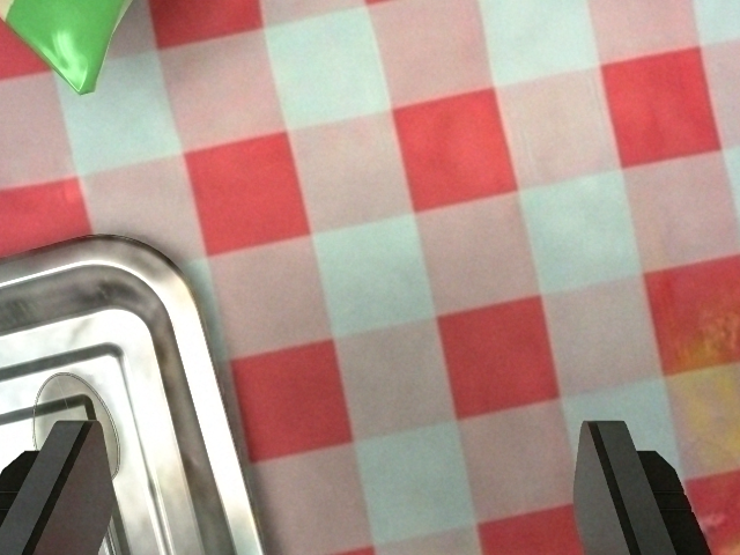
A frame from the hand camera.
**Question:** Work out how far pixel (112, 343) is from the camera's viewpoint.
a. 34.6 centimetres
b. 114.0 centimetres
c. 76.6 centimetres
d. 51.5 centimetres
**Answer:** a.

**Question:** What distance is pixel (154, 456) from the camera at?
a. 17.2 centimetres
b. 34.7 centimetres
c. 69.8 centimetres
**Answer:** b.

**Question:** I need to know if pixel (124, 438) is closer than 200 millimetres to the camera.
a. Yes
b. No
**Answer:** b.

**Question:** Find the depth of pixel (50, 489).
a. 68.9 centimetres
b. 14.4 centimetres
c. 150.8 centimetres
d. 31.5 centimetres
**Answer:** b.

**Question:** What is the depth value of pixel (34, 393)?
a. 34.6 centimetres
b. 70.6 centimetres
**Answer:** a.

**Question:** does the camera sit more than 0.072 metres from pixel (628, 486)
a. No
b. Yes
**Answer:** b.

